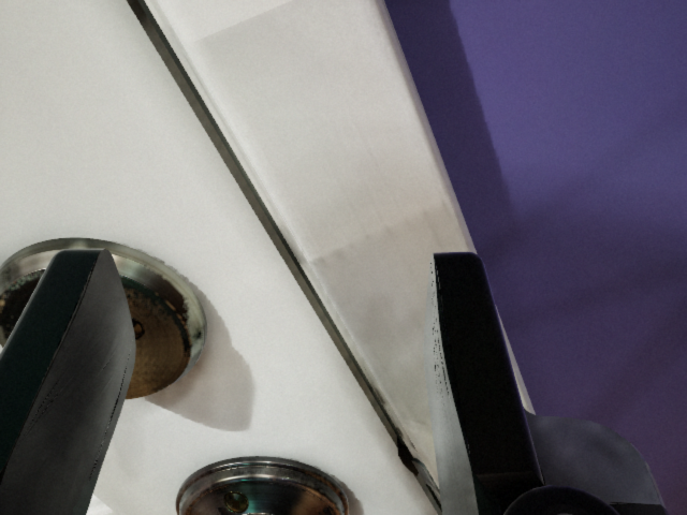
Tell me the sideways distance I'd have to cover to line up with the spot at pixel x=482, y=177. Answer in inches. Right 1.8 inches
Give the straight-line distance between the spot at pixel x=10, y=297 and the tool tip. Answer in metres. 0.121 metres
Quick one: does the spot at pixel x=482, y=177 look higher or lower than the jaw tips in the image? Higher
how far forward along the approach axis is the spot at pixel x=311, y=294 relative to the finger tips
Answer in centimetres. 8.2 centimetres
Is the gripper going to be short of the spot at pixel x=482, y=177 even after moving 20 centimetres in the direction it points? Nope
